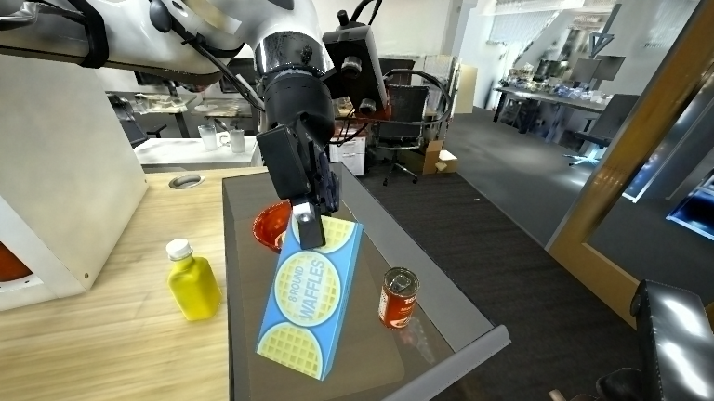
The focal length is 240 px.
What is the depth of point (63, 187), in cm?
40.8
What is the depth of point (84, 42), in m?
0.207
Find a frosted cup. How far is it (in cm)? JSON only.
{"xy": [211, 142], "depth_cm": 103.5}
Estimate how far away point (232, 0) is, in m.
0.229
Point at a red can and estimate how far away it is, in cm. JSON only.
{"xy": [401, 283], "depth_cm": 35.9}
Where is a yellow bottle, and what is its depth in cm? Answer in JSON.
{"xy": [191, 286], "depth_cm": 34.6}
